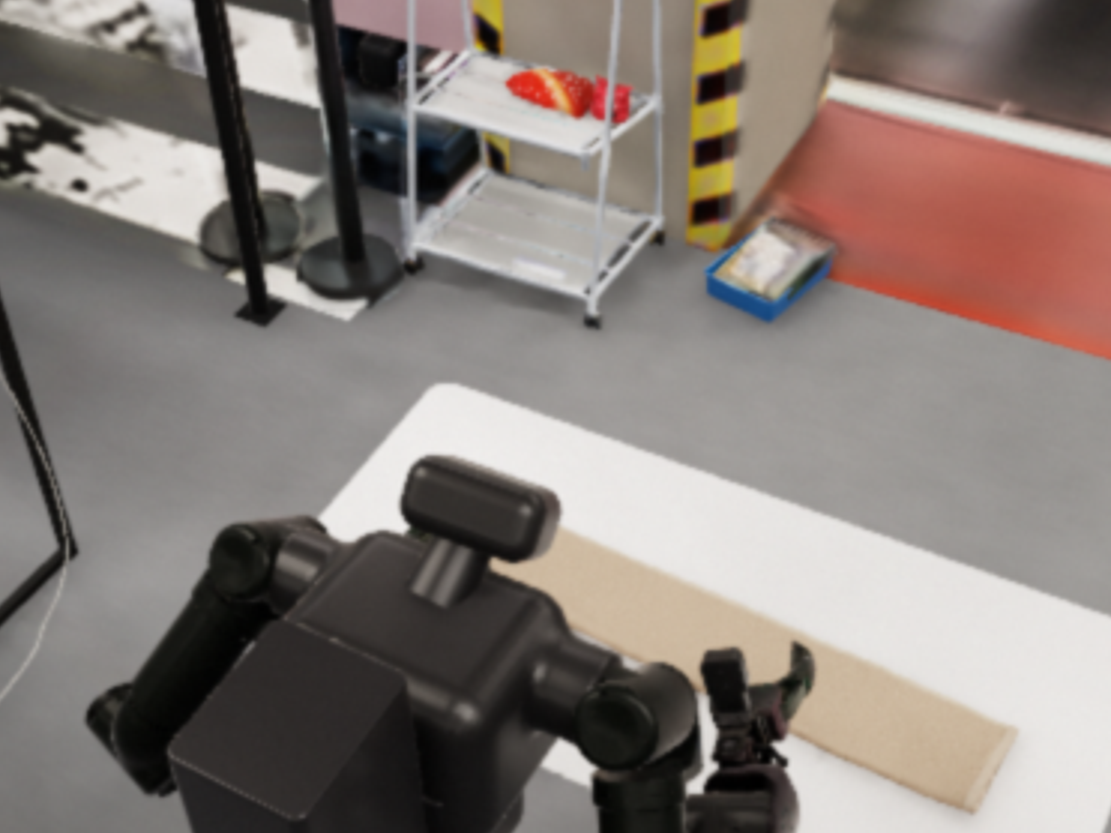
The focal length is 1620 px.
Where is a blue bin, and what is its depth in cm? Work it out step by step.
Position in the image: (774, 277)
Endpoints: (727, 304), (811, 234)
Apparent size = √((811 - 727)² + (304 - 234)²) = 109 px
Real size ≈ 27.4 cm
Depth = focal length · real size / apparent size = 1620 · 27.4 / 109 = 407.2 cm
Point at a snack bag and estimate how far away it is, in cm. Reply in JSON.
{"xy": [570, 85], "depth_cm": 395.9}
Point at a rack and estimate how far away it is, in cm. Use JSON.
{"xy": [573, 253], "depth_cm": 419.0}
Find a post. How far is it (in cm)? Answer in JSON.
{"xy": [351, 292], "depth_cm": 421.7}
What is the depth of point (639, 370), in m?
3.961
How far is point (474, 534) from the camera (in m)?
1.598
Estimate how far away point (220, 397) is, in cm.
399.5
